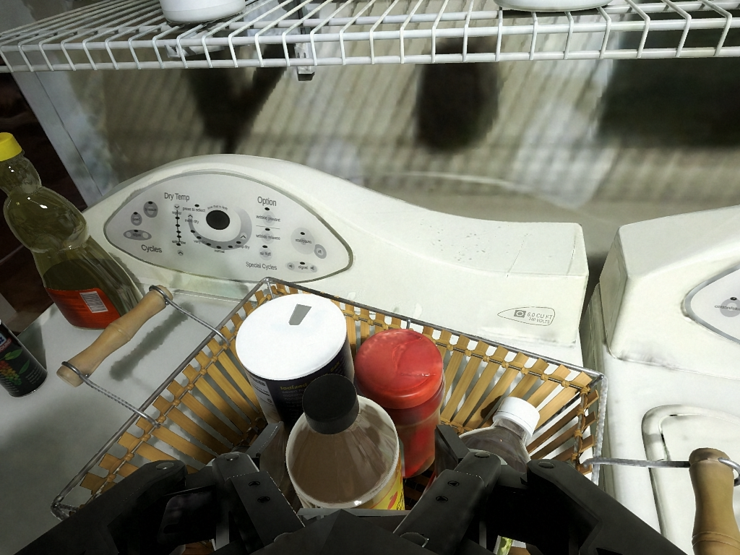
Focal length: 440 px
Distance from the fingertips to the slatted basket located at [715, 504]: 19 cm.
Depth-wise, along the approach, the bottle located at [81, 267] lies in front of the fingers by 30 cm.
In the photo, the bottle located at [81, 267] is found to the left of the gripper.
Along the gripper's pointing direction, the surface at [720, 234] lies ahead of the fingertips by 24 cm.
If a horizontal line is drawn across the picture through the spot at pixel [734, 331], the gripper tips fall below it.
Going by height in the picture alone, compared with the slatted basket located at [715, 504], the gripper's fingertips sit higher.
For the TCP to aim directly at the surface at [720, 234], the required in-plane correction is 34 cm right and 12 cm up.
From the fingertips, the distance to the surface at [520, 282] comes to 34 cm.
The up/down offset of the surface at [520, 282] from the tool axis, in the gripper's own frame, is 7 cm up.
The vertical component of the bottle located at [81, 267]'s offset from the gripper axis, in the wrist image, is 8 cm up.
